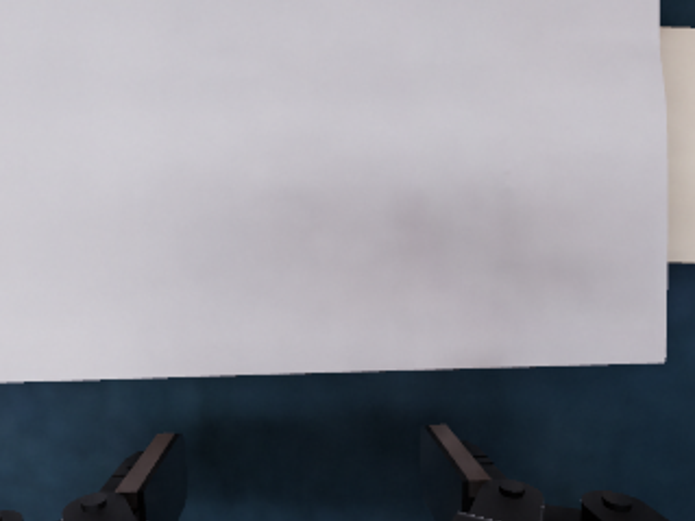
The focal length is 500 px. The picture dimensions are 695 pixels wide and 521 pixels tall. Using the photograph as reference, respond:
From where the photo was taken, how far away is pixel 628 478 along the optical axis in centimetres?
16.9

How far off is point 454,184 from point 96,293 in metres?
0.10

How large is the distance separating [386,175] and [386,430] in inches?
3.20

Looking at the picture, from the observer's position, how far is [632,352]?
0.486 feet

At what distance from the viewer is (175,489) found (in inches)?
4.97

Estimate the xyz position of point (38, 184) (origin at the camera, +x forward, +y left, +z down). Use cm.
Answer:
(13.2, 8.6, -2.1)

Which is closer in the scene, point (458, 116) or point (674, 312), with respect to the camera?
point (458, 116)

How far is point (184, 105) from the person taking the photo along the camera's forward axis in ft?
0.45

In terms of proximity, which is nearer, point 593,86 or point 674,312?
point 593,86

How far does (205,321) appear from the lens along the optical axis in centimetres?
13.5

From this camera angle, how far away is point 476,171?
145mm

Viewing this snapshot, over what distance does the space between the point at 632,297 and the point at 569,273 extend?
20mm

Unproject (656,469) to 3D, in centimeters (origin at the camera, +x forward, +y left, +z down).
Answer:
(17.0, -10.2, 7.1)

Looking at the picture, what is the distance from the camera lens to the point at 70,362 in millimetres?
130

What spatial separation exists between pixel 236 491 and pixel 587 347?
0.382 feet

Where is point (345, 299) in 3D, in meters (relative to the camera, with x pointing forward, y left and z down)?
(0.139, 0.001, 0.012)

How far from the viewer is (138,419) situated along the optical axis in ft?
0.50

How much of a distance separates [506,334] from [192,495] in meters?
0.11

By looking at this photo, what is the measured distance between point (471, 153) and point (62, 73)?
4.56 inches

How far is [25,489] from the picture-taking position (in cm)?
14.7
